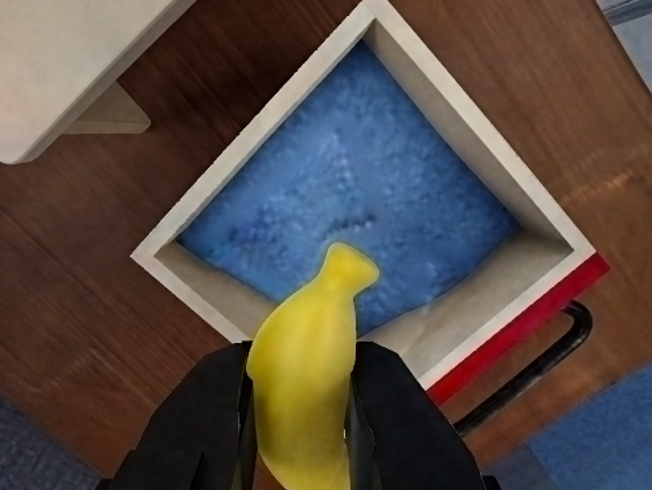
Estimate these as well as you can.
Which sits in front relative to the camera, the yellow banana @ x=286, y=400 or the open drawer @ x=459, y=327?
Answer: the yellow banana
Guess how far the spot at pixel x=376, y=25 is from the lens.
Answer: 12.2 centimeters
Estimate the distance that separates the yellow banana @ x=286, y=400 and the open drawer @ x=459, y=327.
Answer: 9.6 centimeters
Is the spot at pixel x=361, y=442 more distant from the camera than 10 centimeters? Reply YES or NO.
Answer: NO
